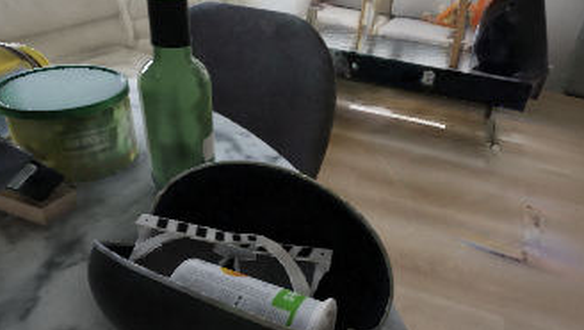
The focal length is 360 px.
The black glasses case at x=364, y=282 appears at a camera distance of 8.7 in.
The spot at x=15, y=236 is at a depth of 10.8 in.
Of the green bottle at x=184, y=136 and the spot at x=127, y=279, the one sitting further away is the green bottle at x=184, y=136.
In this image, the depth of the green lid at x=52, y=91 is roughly 12.1 in.
